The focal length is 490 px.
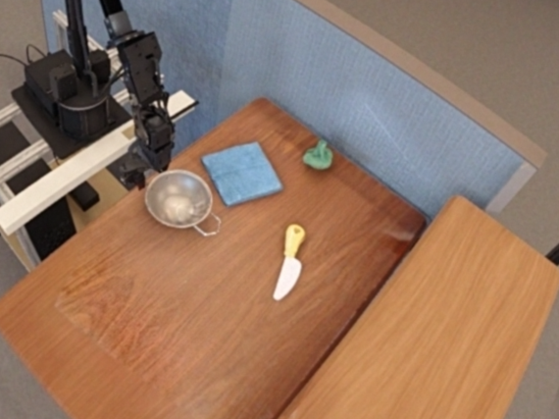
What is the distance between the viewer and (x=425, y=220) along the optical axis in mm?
810

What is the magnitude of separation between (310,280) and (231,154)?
252 mm

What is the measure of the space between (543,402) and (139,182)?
1.309 meters

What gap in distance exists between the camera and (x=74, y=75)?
67.9 centimetres

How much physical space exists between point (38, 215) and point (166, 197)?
39.6 cm

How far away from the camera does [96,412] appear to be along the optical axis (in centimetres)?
55.1

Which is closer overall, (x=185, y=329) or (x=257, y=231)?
(x=185, y=329)

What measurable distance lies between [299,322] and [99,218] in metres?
0.334

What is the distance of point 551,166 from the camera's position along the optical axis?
1.875 m

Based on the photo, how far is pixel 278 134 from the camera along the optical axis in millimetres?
864

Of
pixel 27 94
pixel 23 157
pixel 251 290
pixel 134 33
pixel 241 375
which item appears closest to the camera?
pixel 134 33

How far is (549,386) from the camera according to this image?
1.288 metres

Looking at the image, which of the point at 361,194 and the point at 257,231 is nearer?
the point at 257,231

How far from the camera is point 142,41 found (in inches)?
21.75

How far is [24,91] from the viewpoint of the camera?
797mm

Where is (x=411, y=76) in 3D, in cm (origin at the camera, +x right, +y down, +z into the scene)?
(19.2, -19.7, 68.0)

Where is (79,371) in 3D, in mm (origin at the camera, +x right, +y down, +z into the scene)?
(-262, 209, 576)
